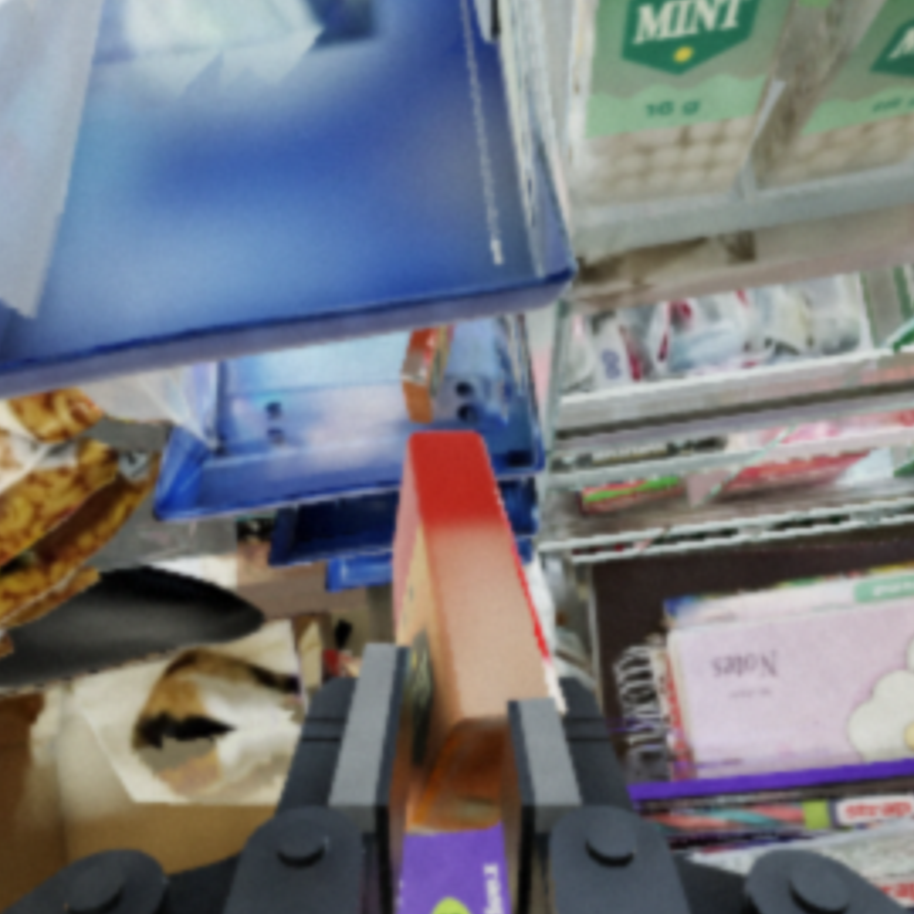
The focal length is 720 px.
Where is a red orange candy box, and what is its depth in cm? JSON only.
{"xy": [475, 668], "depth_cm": 10.1}
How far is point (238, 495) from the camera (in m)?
0.32
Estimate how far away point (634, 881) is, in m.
0.07
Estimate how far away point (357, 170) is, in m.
0.22
